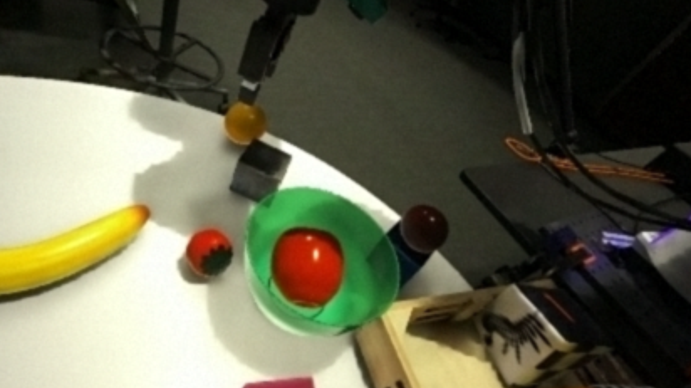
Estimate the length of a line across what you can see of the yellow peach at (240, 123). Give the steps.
Physical size ≈ 5.9 cm
Edges: (223, 123), (266, 123)
Size in pixels = 266 - 223 = 43 px
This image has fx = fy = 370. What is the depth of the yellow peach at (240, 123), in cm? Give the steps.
Distance = focal length × physical size / size in pixels = 370 × 5.9 / 43 = 50.8 cm
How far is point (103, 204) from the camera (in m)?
0.389
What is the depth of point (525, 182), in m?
0.705
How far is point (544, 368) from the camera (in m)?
0.373
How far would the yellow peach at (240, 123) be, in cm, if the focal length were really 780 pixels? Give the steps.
Distance = focal length × physical size / size in pixels = 780 × 5.9 / 43 = 107.0 cm
